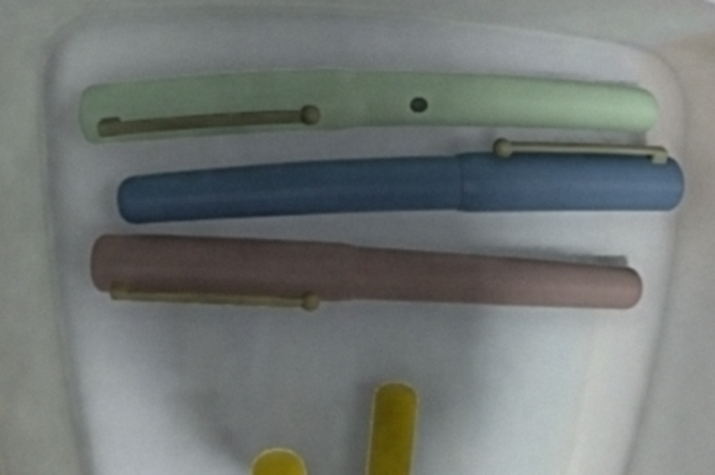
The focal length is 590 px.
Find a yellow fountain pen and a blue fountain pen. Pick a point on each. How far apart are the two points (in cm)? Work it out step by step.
Yellow fountain pen: at (394, 443), depth ~ 14.7 cm
Blue fountain pen: at (442, 181), depth ~ 12.6 cm
Difference in the image plane ~ 6.3 cm
Depth difference = 14.7 - 12.6 = 2.1 cm
Straight-line distance = sqrt(difference in the image plane**2 + depth difference**2) = sqrt(6.3**2 + 2.1**2) = 6.6 cm
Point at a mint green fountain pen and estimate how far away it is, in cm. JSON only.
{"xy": [493, 102], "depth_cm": 12.1}
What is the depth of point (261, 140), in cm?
13.7
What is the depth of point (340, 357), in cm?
15.4
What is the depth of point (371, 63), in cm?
13.1
